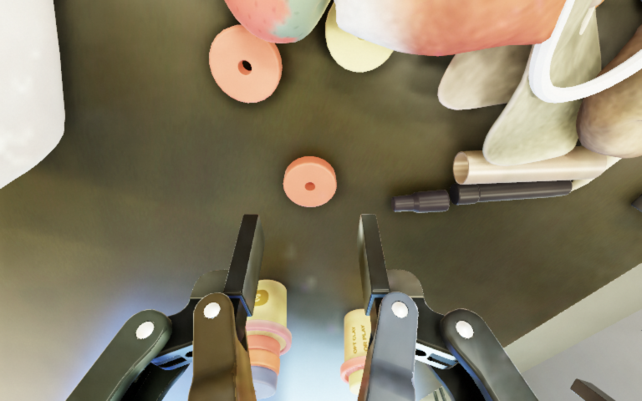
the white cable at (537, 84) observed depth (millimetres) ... 116
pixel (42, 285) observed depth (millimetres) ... 268
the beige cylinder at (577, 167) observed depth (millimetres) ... 169
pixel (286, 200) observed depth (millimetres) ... 208
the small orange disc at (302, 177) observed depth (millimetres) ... 183
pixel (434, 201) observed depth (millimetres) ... 192
